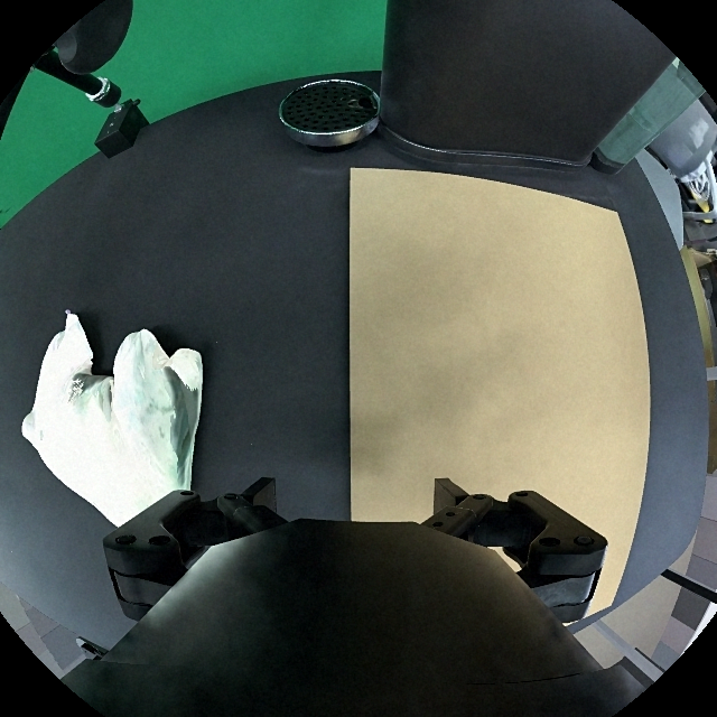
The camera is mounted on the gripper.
From the lens, the white towel at (123, 445) is about 177 mm away.
The round black tray at (320, 140) has a depth from the camera of 198 mm.
The depth of point (436, 71) is 136 mm.
